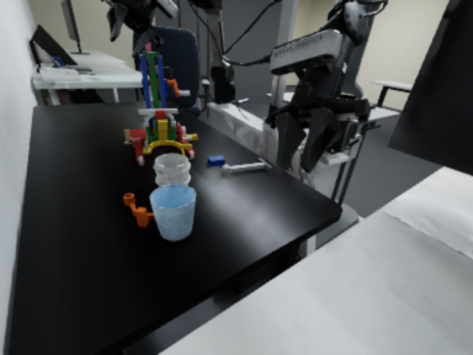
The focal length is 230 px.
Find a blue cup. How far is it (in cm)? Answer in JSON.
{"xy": [179, 212], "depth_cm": 37.0}
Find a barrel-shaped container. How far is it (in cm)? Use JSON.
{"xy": [180, 163], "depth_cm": 56.1}
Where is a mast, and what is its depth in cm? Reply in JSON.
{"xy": [164, 85], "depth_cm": 68.0}
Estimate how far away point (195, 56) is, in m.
1.727
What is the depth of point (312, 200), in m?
0.570
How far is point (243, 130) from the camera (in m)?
1.069
